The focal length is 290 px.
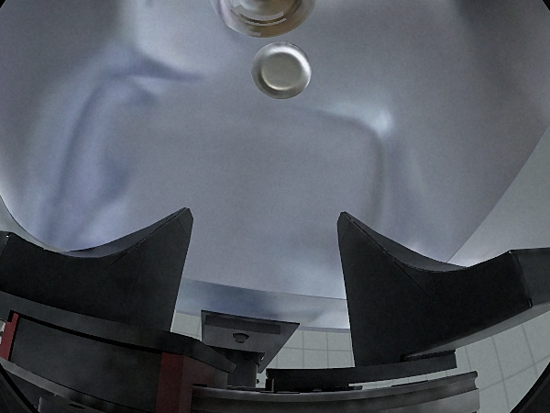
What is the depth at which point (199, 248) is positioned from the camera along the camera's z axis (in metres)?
0.233

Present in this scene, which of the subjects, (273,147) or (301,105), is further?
(273,147)

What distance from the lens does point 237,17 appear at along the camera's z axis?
249mm

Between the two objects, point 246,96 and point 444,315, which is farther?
point 246,96

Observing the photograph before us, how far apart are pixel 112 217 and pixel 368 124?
11.66 inches

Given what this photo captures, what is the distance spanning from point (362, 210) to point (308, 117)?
0.128 meters

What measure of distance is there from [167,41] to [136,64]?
4.9 centimetres

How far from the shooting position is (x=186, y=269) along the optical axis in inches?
8.59

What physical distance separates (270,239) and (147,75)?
0.781 feet

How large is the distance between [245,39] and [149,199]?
7.53 inches

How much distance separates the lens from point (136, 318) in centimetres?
8.8

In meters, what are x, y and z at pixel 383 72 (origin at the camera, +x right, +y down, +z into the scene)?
(0.121, -0.149, 0.277)

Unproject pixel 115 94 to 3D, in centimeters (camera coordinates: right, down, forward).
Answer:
(-19.4, -13.8, 29.2)

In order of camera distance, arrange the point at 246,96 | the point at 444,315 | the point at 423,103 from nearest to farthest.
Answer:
the point at 444,315 < the point at 423,103 < the point at 246,96

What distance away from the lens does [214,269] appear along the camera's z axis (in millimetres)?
224

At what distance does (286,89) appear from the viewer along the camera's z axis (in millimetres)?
293

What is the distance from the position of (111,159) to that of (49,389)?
299 millimetres

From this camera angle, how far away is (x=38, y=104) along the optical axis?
0.179 m

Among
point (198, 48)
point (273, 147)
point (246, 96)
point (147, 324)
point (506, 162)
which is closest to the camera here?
point (147, 324)

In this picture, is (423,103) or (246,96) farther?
(246,96)

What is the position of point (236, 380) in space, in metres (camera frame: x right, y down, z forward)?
(-0.042, 0.194, 0.276)

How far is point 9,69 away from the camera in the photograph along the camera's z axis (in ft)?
0.432

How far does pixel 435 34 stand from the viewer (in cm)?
20.9
